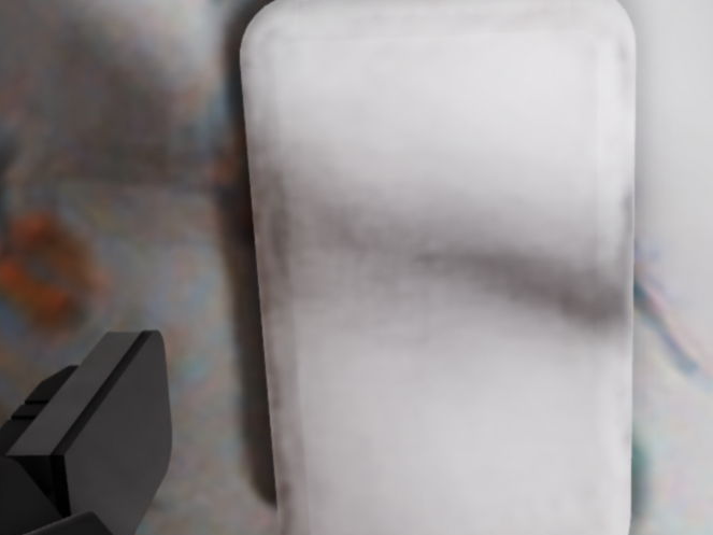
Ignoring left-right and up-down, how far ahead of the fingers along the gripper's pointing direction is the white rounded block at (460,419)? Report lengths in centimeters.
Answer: 2.0 cm
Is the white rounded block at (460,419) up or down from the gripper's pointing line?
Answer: down
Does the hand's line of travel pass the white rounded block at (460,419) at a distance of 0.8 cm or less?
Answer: no
